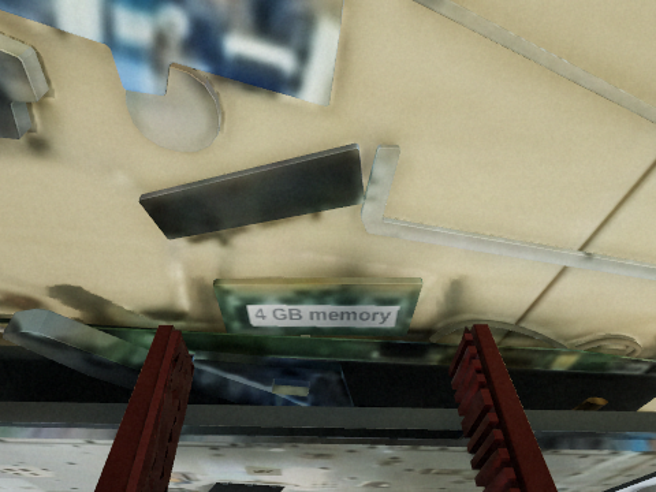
What distance separates the green ram stick seen at (x=309, y=299) from the camera? Report lengths in millimeters. Leave out the unit. -> 143
Depth reading at the thin grey rod seen at (x=528, y=48)? Report lengths in millimeters. Leave out the unit. -> 88
Judge whether the black strip seen at (x=248, y=200) lies more than 60mm away from the camera. Return a boolean. -> true
Is point (x=552, y=53) in excess of 180mm from the lens? Return a boolean. -> false
Let me know the depth of the thin silver strip seen at (x=447, y=237). Report lengths in millimeters. Leave out the unit. -> 125
Guess how far point (x=443, y=485) is from the lens. Report lengths in millimeters. Leave out the unit. -> 212
Along the viewing direction, how far away is point (x=496, y=29)? Report lengths in millimeters. Leave out the unit. -> 85
Determine whether point (x=187, y=85) is positioned at a distance of less than 37mm from the camera. Return a boolean. -> false
